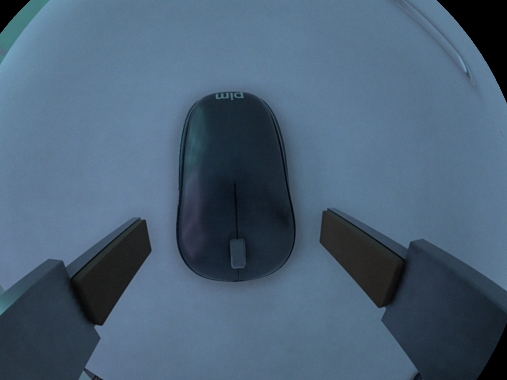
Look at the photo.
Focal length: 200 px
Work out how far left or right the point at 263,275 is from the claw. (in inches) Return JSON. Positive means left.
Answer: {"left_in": -0.6}
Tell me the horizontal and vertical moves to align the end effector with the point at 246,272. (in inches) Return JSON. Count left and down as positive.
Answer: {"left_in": -0.2, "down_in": 0.9}
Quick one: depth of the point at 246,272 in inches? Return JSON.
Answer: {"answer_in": 3.8}
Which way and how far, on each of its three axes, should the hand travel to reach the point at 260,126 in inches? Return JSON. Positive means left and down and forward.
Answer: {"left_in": -0.4, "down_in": -1.7, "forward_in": 0.4}
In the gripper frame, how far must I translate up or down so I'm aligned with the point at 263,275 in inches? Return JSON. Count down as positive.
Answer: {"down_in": 1.1}
